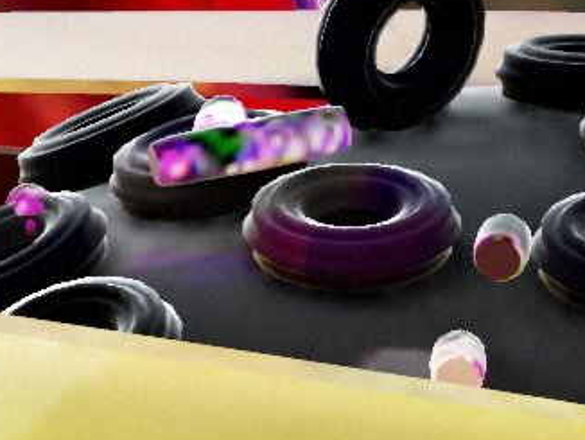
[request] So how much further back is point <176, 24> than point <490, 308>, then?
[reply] 296 millimetres.
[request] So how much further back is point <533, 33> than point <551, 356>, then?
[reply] 291 millimetres.
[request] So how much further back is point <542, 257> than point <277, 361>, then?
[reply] 170 millimetres.
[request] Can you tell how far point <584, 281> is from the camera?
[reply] 1117 millimetres.
